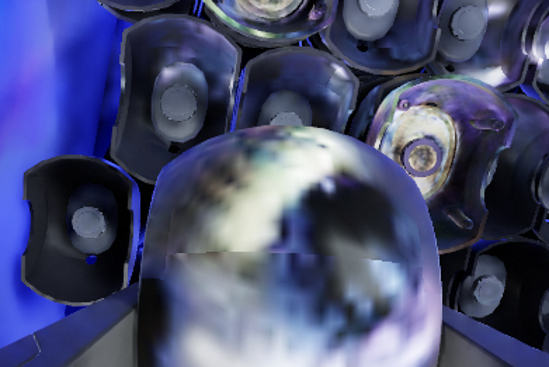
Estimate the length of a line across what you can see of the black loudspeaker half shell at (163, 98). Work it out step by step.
Real size ≈ 5.7 cm
Endpoints: (121, 94), (232, 106)
Apparent size = √((232 − 121)² + (106 − 94)²) = 112 px
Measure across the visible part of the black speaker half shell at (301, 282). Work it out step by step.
Real size ≈ 5.6 cm
Endpoints: (139, 282), (440, 282)
Apparent size = 440 − 139 = 301 px
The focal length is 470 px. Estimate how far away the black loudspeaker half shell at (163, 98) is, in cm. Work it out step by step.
Depth = focal length × real size ÷ apparent size = 470 × 5.7 ÷ 112 = 23.9 cm
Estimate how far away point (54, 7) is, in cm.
24.2
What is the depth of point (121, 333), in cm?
8.3
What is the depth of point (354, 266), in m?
0.08
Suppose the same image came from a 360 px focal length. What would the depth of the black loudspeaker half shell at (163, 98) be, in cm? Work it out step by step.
Depth = focal length × real size ÷ apparent size = 360 × 5.7 ÷ 112 = 18.3 cm
